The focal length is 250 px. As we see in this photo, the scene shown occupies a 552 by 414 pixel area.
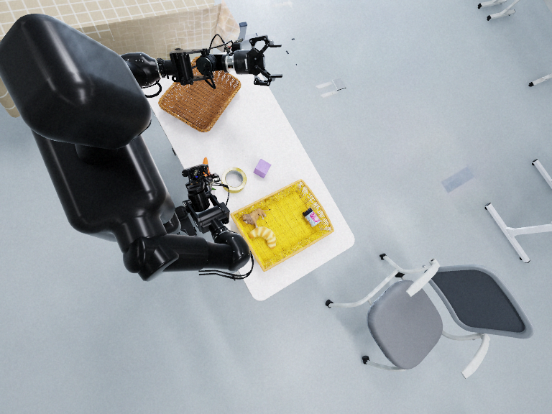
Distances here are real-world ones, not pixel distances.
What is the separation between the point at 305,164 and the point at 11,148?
1.891 metres

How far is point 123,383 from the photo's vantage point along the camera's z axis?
4.889 feet

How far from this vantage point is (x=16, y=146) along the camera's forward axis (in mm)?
1627

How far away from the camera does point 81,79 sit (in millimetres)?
307

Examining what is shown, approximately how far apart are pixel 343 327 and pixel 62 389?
5.866 feet

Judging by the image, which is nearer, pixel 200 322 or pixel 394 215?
pixel 200 322

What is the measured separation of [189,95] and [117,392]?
5.653 feet

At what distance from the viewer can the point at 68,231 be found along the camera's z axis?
1594mm

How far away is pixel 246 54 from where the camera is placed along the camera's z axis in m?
0.839

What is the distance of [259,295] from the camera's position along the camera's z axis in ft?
3.547

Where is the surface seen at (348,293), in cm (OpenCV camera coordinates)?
(57.7, 68.5, 198.4)

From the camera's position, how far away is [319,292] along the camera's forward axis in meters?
1.925

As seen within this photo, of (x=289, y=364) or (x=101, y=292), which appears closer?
(x=101, y=292)

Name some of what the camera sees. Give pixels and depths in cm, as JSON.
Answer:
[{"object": "yellow croissant", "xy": [257, 233], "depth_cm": 110.3}, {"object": "yellow tape", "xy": [226, 172], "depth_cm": 112.2}, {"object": "yellow basket", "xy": [288, 224], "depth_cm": 118.5}, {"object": "chair", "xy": [403, 324], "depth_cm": 154.2}]

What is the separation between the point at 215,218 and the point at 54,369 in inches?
59.85

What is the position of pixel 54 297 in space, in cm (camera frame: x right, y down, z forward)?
(-132.6, 54.0, 150.0)

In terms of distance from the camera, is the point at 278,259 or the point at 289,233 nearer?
the point at 278,259

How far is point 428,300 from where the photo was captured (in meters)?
1.627
